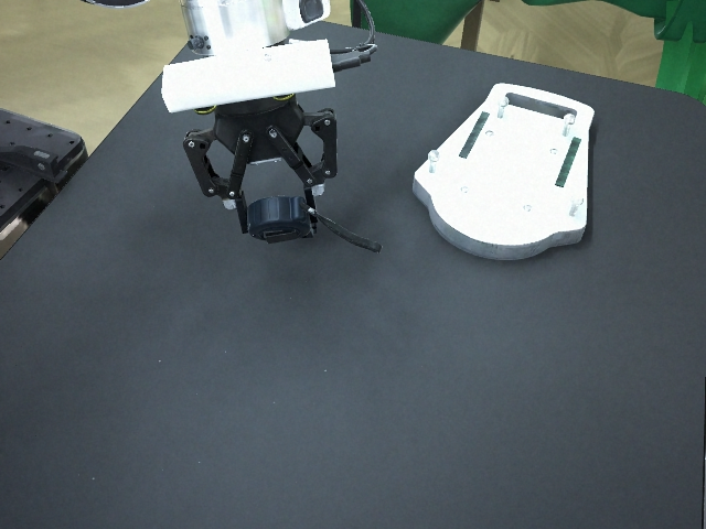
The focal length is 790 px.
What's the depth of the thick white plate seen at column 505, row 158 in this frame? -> 888 millimeters
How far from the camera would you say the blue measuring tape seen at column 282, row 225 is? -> 737 millimeters
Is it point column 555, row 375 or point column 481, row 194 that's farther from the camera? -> Point column 481, row 194
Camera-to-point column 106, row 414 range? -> 678 millimeters
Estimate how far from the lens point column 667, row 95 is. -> 1016 millimeters
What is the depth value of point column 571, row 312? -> 769 millimeters
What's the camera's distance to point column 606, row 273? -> 805 millimeters
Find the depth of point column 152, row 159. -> 903 millimeters
